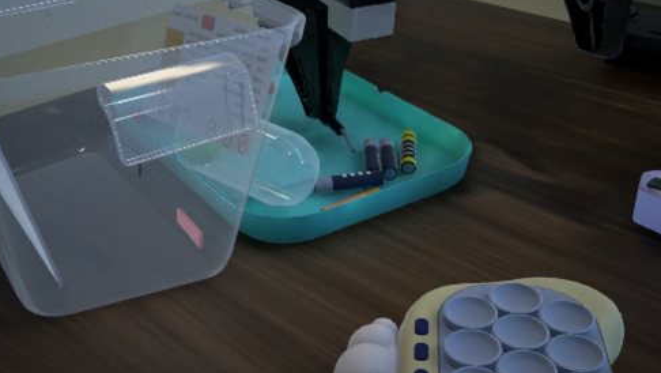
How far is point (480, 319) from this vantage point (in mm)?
331

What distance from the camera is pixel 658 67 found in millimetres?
673

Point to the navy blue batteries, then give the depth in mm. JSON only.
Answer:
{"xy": [374, 161], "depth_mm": 524}

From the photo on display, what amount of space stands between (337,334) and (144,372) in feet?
0.295

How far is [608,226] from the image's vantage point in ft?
1.557

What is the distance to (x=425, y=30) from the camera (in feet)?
2.574

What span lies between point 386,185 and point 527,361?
221 millimetres

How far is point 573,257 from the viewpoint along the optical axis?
0.448 m

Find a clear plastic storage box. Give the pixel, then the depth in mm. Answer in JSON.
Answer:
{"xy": [138, 131], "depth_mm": 337}

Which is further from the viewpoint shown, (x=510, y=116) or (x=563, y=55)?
(x=563, y=55)

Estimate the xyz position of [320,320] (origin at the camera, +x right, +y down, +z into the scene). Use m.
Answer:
(-0.005, 0.064, 0.404)

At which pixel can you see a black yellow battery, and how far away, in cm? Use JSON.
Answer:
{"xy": [410, 162], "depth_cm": 52.2}

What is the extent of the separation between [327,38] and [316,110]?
0.059 m

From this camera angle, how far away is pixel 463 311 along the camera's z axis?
335 millimetres

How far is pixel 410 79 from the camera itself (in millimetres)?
677

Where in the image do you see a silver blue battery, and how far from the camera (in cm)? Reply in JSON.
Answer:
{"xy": [348, 180], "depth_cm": 50.5}

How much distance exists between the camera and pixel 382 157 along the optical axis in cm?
53.1

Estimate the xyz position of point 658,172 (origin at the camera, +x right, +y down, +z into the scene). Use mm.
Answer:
(179, -8, 461)

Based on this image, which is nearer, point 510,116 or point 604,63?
point 510,116

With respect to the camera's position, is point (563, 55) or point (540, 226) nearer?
point (540, 226)

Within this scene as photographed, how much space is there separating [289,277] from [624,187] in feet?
0.724
